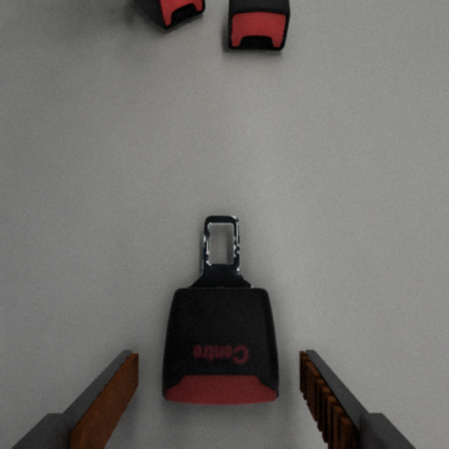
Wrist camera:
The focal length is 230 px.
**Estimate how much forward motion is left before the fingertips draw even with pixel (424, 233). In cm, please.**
Estimated 4.4 cm.

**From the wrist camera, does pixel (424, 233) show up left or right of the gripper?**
Pixel (424, 233)? right.

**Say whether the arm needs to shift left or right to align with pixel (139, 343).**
For pixel (139, 343), it's left.

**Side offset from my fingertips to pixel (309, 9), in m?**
Around 0.088 m to the right.

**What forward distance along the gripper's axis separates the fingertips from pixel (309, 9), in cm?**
About 12.7 cm, forward only.

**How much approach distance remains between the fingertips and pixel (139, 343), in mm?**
Roughly 24 mm ahead of the tips.

